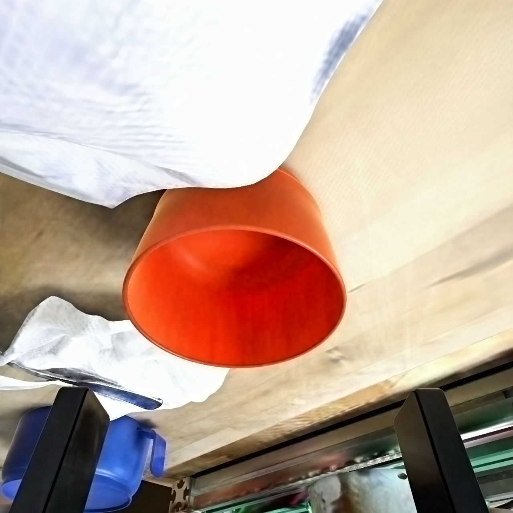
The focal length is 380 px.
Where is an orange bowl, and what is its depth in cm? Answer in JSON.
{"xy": [250, 281], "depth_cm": 17.7}
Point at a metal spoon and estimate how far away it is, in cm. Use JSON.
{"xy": [151, 403], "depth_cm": 27.0}
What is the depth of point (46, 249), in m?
0.175
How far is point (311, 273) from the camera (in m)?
0.158
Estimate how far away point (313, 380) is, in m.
0.260
